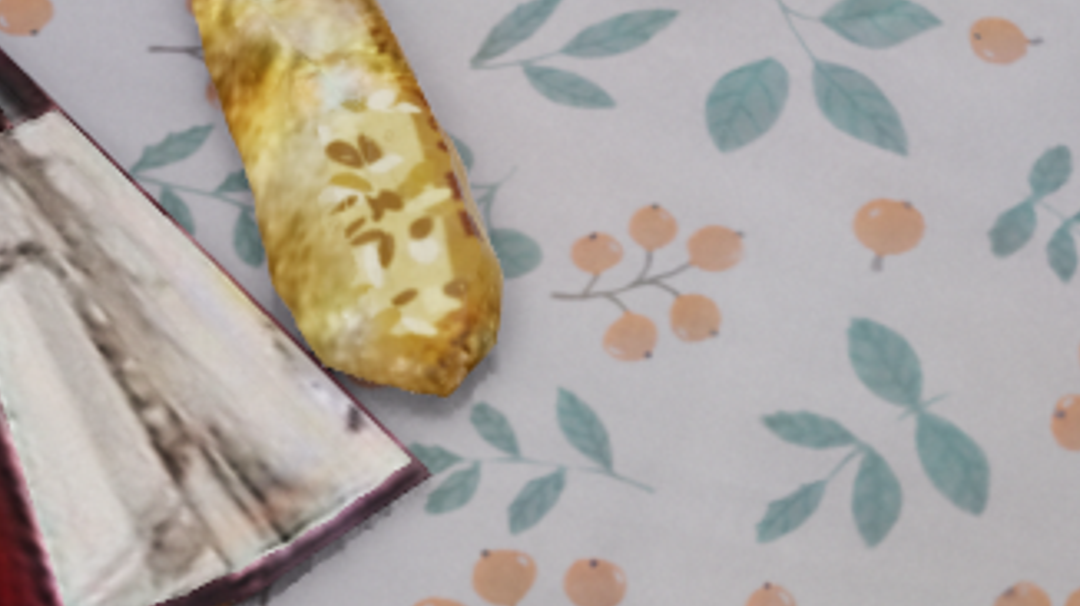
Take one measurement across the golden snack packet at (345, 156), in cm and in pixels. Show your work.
Actual size ≈ 6.9 cm
Opposite edges: (252, 190), (440, 123)
Apparent size = √((440 - 252)² + (190 - 123)²) = 200 px
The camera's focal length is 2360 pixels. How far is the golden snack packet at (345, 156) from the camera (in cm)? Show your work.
Distance from the camera = focal length × actual size / apparent size = 2360 × 6.9 / 200 = 81.4 cm
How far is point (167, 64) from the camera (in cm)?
86.3
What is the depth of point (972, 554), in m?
0.778
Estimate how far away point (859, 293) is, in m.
0.834
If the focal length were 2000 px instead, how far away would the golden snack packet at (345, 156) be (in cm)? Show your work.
Distance from the camera = focal length × actual size / apparent size = 2000 × 6.9 / 200 = 69.0 cm
